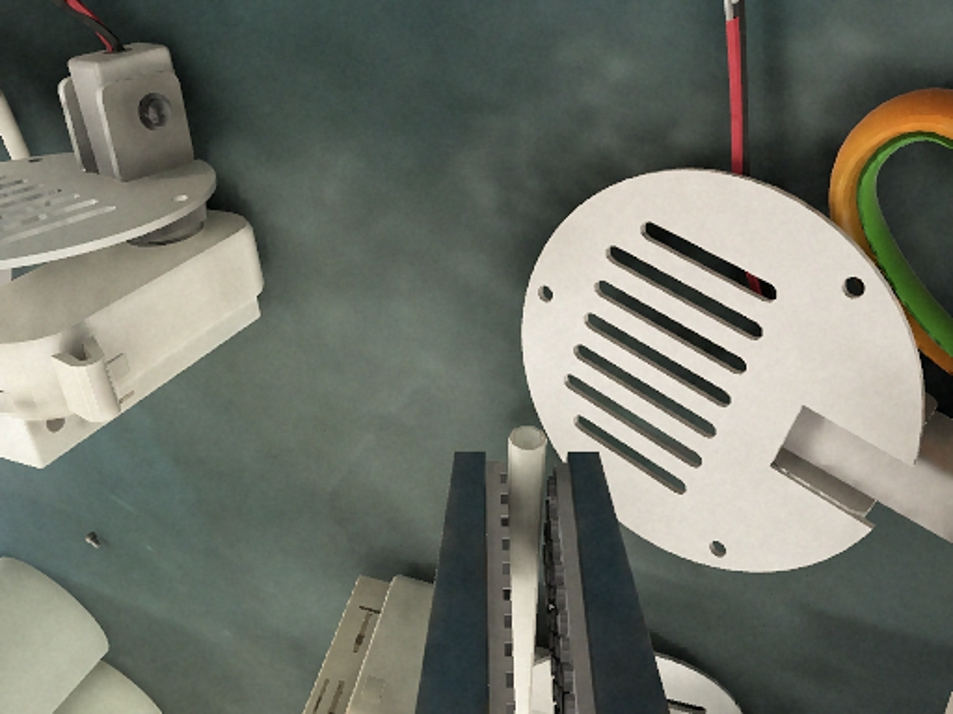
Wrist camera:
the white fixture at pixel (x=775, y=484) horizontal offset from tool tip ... right: 5.0cm
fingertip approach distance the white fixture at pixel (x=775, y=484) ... 2.9cm
